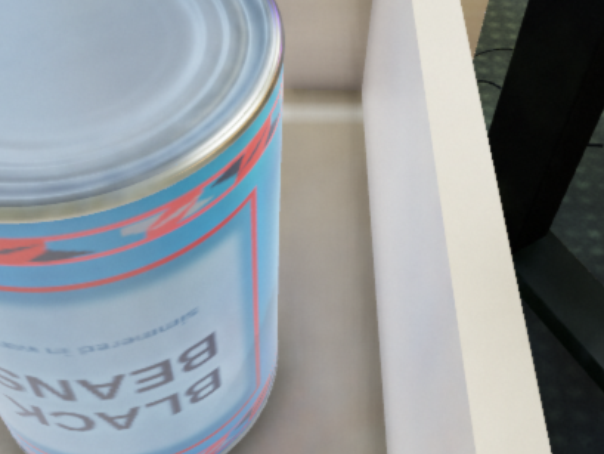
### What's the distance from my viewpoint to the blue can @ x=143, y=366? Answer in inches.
6.0

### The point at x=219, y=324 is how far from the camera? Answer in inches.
6.2

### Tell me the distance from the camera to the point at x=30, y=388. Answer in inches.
6.1

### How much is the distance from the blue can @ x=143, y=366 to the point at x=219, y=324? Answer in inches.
0.6

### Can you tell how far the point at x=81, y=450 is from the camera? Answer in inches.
7.1

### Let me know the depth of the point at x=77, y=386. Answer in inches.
6.0

